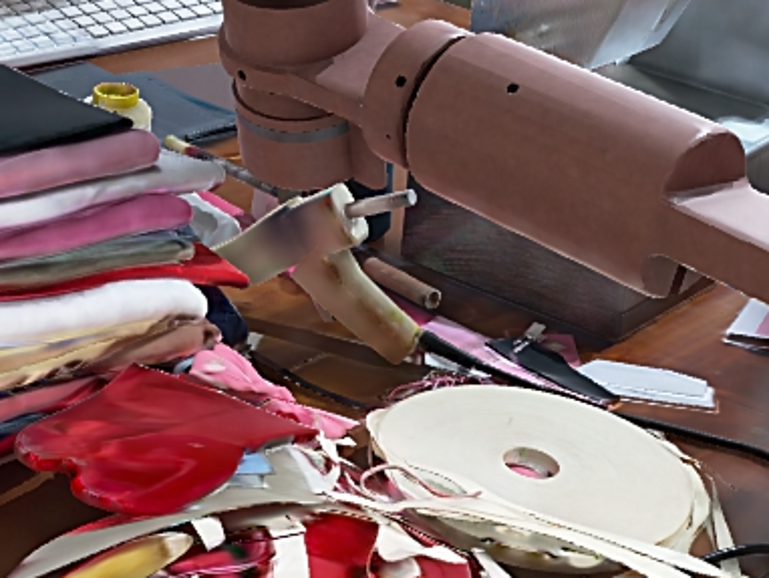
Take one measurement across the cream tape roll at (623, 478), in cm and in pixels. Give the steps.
Real size ≈ 19.2 cm
Opposite edges: (370, 440), (726, 526)
Size in pixels = √((726 − 370)² + (526 − 440)²) = 366 px
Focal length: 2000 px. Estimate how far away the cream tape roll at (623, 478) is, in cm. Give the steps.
Distance from the camera = focal length × real size ÷ size in pixels = 2000 × 19.2 ÷ 366 = 104.9 cm
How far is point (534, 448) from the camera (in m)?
1.098
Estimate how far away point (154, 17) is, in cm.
175.7
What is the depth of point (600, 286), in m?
1.260
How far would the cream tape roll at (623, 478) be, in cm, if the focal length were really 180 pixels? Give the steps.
Distance from the camera = focal length × real size ÷ size in pixels = 180 × 19.2 ÷ 366 = 9.4 cm
